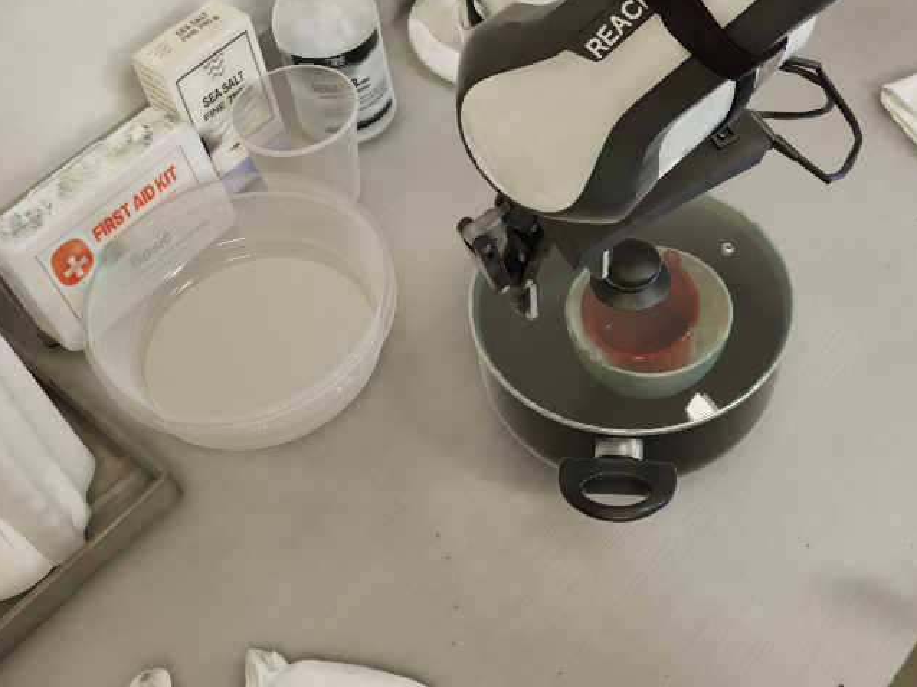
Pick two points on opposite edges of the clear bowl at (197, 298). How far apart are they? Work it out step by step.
True size ≈ 26.0 cm
Edges: (85, 351), (388, 250)
Size in pixels = sqrt((388 - 85)^2 + (351 - 250)^2) = 319 px
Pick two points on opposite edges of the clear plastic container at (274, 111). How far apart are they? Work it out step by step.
True size ≈ 11.0 cm
Edges: (232, 132), (356, 132)
Size in pixels = 356 - 232 = 124 px
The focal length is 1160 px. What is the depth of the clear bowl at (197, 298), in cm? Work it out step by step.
Distance = focal length * true size / size in pixels = 1160 * 26.0 / 319 = 94.5 cm
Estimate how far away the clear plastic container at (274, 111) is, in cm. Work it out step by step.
Distance = focal length * true size / size in pixels = 1160 * 11.0 / 124 = 102.9 cm
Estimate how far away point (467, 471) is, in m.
0.93
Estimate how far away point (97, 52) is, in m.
1.01
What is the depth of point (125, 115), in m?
1.07
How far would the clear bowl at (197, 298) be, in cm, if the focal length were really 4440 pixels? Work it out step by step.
Distance = focal length * true size / size in pixels = 4440 * 26.0 / 319 = 361.9 cm
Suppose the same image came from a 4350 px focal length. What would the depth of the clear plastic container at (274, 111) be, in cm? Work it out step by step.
Distance = focal length * true size / size in pixels = 4350 * 11.0 / 124 = 385.9 cm
